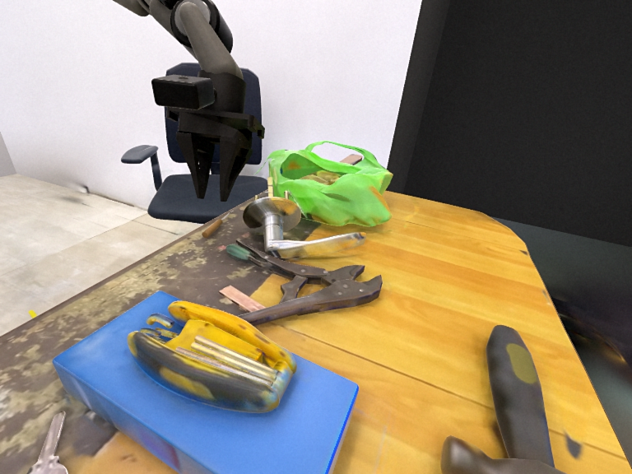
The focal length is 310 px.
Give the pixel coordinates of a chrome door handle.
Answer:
[271,220]

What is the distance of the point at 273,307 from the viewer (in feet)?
0.868

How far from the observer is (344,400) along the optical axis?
7.07 inches

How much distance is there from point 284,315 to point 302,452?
0.397 feet

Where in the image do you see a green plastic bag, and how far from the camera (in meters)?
(346, 194), 0.399 meters

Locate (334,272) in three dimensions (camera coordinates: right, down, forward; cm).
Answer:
(2.0, 3.8, 32.5)

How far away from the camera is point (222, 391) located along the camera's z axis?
0.160m

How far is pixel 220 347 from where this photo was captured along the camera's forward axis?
180mm

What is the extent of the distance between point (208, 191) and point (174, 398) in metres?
1.272

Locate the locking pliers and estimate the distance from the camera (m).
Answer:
[341,286], 0.303 m

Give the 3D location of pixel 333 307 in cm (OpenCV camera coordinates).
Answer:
(1.7, 6.6, 28.7)

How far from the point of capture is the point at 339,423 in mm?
167

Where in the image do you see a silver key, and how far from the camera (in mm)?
(45,465), 160 mm

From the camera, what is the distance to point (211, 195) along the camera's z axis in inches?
51.78

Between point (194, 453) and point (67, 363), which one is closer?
point (194, 453)

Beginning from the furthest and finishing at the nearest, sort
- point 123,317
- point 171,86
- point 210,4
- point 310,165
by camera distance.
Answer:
1. point 310,165
2. point 210,4
3. point 171,86
4. point 123,317

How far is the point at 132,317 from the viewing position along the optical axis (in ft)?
0.721

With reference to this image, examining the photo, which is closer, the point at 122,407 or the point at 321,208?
the point at 122,407

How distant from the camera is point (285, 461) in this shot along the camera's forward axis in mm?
149

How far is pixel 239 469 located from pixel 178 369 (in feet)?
0.187

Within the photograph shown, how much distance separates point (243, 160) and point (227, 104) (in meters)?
0.070
